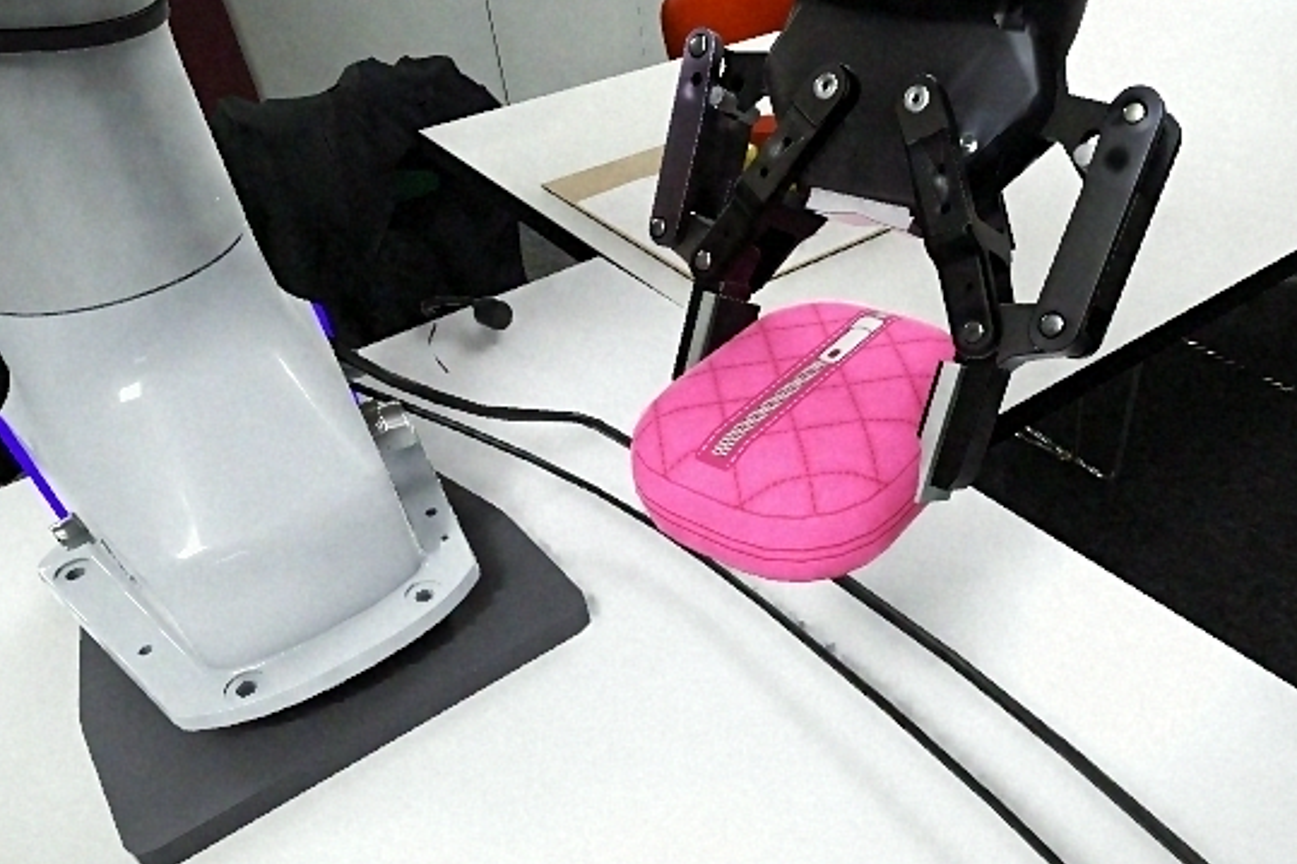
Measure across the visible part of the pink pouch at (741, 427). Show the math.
True span ≈ 7.5 cm
Edge pixels: (642, 409), (921, 461)
Apparent span = √((921 − 642)² + (461 − 409)²) = 284 px
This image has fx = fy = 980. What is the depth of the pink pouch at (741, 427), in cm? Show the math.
Distance from the camera = focal length × true span ÷ apparent span = 980 × 7.5 ÷ 284 = 25.9 cm
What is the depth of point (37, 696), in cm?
46.0
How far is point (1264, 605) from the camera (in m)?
1.48
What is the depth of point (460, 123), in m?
1.05
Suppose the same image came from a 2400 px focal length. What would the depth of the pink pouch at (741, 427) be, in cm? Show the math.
Distance from the camera = focal length × true span ÷ apparent span = 2400 × 7.5 ÷ 284 = 63.4 cm
